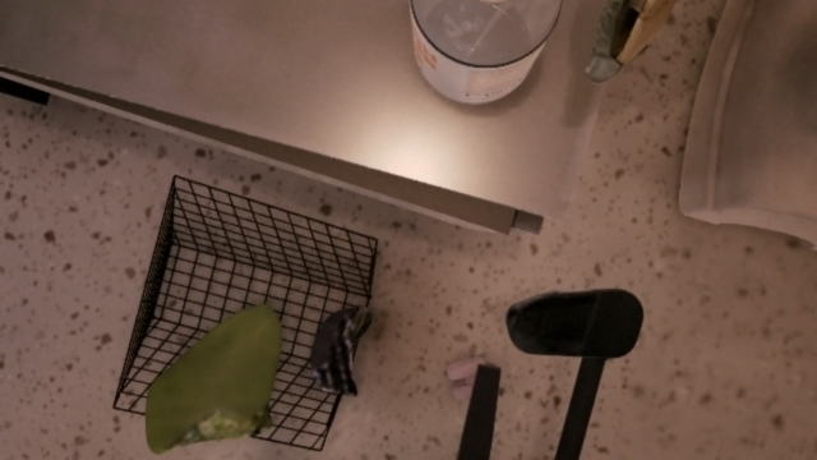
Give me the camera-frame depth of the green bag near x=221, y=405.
Roughly 132 cm from the viewpoint.
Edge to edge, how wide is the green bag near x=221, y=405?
19 cm, roughly.
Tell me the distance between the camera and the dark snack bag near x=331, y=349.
Somewhere near 137 cm.
